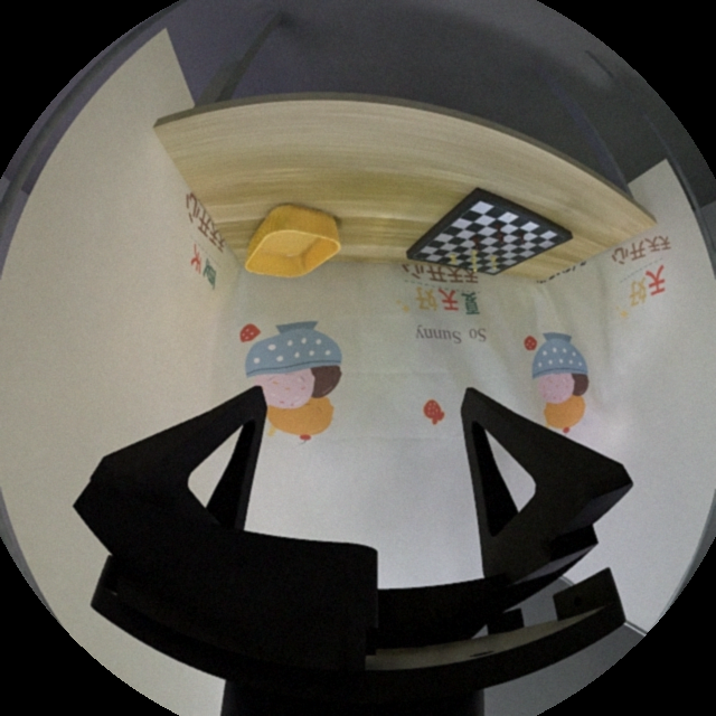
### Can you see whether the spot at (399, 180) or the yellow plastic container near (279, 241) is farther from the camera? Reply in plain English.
Of the two, the spot at (399, 180) and the yellow plastic container near (279, 241), the farther is the yellow plastic container near (279, 241).

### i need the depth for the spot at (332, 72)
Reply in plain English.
Relative to the camera, the spot at (332, 72) sits at a depth of 61.0 centimeters.

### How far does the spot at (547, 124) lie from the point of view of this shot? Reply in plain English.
The distance from the camera to the spot at (547, 124) is 70.3 centimeters.

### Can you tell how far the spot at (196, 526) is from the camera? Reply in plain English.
The distance from the camera to the spot at (196, 526) is 3.7 centimeters.

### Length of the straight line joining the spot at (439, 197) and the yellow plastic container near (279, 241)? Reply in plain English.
The distance separating the spot at (439, 197) and the yellow plastic container near (279, 241) is roughly 39.1 centimeters.

